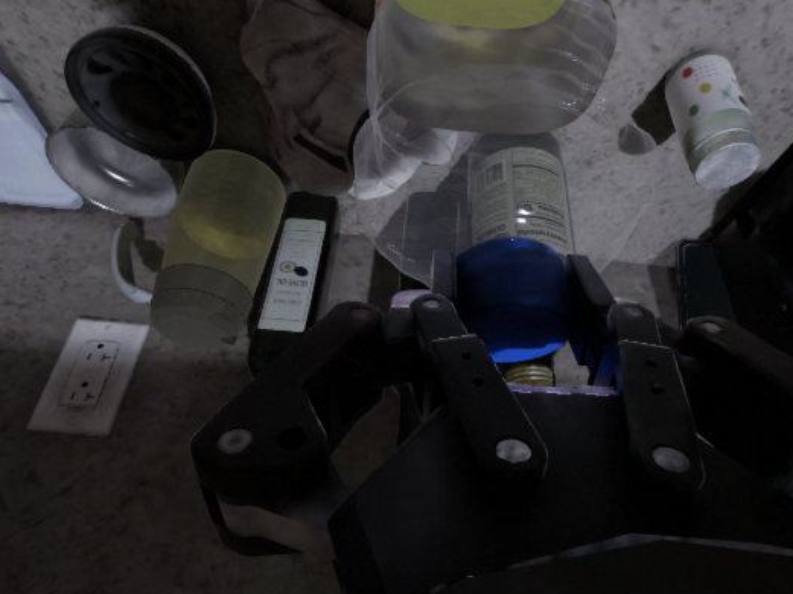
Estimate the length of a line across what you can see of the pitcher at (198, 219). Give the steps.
Actual size ~ 18.6 cm
Opposite edges: (161, 333), (221, 149)
Size in the image = sqrt((221 - 161)**2 + (333 - 149)**2) = 194 px
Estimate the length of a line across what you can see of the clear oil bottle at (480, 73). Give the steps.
Actual size ~ 10.4 cm
Opposite edges: (367, 73), (623, 73)
Size in the image = 623 - 367 = 256 px
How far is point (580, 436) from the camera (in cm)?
9.0
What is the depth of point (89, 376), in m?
0.442
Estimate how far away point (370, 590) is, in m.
0.067
